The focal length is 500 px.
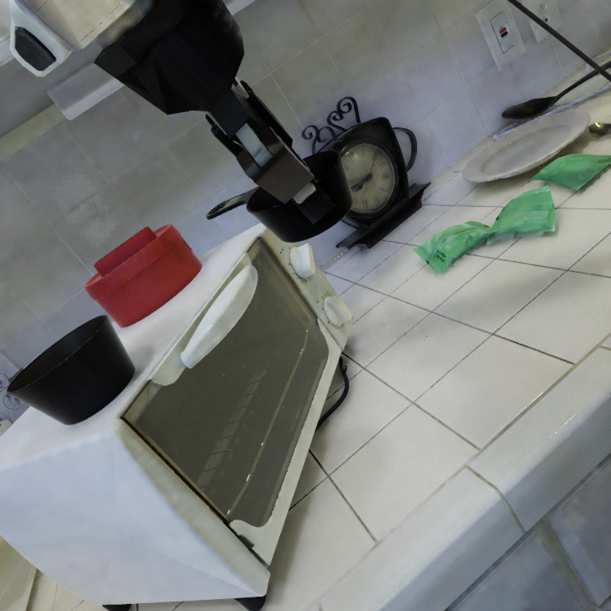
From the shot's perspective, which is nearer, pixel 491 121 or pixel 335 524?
pixel 335 524

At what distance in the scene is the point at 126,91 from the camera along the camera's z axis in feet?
2.602

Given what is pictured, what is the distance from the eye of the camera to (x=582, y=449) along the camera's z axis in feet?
1.269

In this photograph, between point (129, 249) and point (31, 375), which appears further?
point (129, 249)

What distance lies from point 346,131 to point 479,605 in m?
0.741

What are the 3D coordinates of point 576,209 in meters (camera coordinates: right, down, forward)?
(0.340, -0.120, 0.626)

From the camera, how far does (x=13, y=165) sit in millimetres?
762

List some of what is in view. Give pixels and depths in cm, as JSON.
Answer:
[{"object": "black measuring cup", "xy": [65, 366], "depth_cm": 34.0}, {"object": "green packet", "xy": [530, 210], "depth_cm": 63.0}, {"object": "red round container", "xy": [135, 290], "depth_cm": 52.3}, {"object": "white plate", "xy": [547, 133], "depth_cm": 85.3}, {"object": "white toaster oven", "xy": [189, 467], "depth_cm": 36.8}, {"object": "black clock", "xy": [356, 146], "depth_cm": 86.7}]

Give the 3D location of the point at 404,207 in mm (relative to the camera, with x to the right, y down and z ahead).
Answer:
(184, -183, 926)

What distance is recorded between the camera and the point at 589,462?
0.393 m

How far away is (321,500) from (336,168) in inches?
11.73

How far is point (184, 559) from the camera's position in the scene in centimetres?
37.8

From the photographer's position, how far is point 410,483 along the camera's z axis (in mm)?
421

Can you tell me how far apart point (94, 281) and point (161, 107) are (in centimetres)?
34.2

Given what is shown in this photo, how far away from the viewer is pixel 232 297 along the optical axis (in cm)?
42.4

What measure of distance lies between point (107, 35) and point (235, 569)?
0.354 m

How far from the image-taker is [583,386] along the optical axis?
40.1cm

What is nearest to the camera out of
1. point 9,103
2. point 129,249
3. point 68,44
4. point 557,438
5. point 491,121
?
point 68,44
